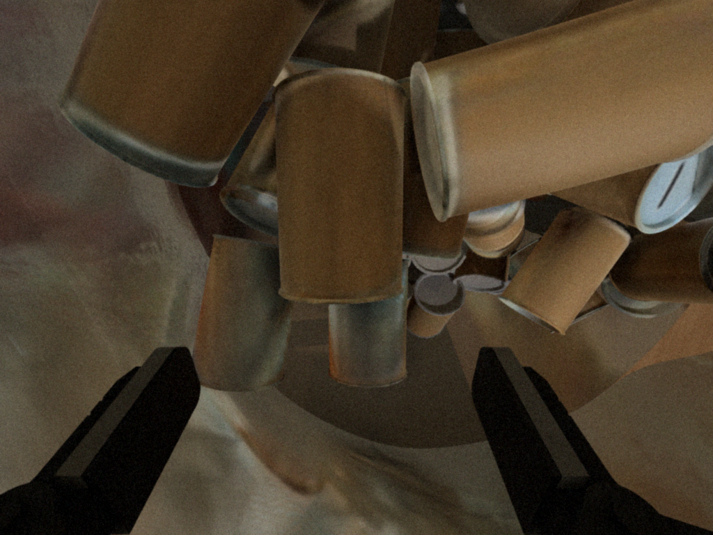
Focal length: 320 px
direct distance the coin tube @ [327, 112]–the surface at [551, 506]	14 cm
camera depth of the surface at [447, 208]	12 cm
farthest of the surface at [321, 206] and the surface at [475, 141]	the surface at [321, 206]
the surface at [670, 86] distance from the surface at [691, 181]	17 cm
